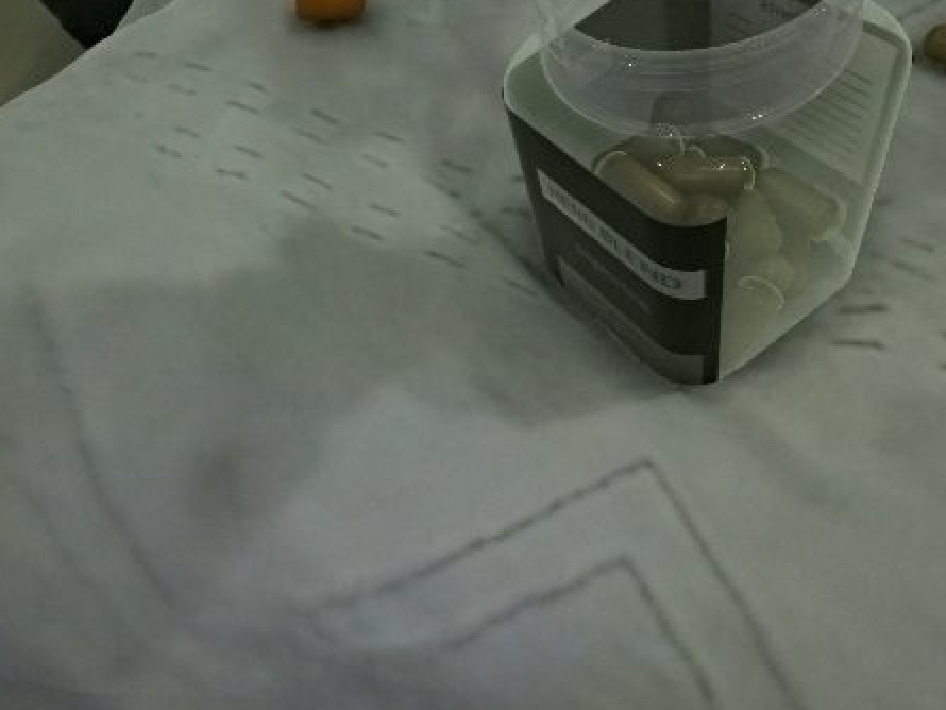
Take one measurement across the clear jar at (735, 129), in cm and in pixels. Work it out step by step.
Actual size ≈ 8.9 cm
Endpoints: (506, 71), (881, 167)
Apparent size = √((881 − 506)² + (167 − 71)²) = 387 px
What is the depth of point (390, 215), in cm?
25.1
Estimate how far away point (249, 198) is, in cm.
24.5
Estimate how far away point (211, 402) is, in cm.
19.8
